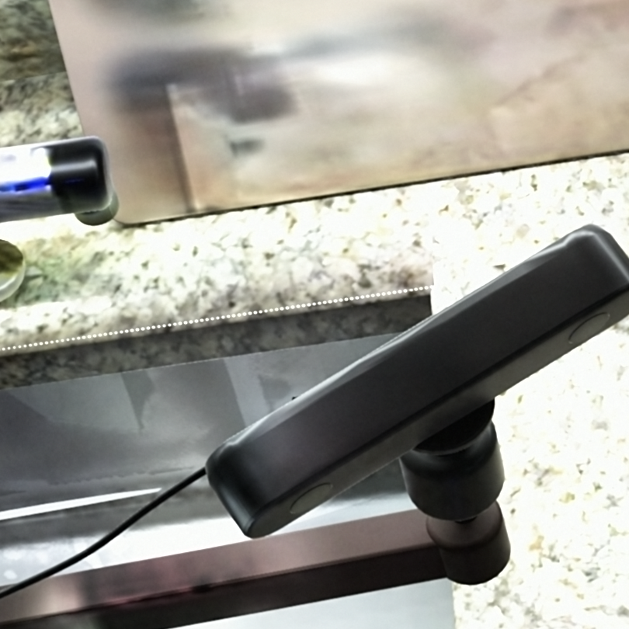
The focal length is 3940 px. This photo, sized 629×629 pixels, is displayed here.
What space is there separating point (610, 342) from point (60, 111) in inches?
13.42

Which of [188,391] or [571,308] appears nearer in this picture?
[571,308]

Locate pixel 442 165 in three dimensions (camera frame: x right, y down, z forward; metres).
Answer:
(0.065, -0.076, 2.006)

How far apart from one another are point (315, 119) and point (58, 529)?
0.296 meters

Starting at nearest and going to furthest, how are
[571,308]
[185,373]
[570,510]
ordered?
[571,308] < [570,510] < [185,373]

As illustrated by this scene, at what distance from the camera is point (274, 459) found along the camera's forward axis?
1409 millimetres

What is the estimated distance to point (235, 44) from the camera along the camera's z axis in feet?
6.461

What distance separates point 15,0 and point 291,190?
0.180m

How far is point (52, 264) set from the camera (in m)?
2.028

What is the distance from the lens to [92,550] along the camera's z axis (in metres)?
1.488

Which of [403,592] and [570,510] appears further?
[403,592]

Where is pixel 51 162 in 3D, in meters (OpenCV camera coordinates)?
(-0.130, -0.075, 1.945)

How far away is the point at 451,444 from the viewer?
143.3cm

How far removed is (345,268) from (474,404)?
0.562 metres

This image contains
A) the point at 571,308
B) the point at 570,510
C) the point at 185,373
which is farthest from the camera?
the point at 185,373

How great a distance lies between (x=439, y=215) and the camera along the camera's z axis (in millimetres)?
2000

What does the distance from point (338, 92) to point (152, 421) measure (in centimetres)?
22.0

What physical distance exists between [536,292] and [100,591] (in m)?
0.217

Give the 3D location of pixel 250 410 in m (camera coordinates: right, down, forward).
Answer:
(-0.034, 0.051, 2.080)

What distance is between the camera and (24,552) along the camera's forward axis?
2.135 meters

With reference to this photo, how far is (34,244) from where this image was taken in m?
2.038

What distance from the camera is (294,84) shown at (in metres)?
1.981
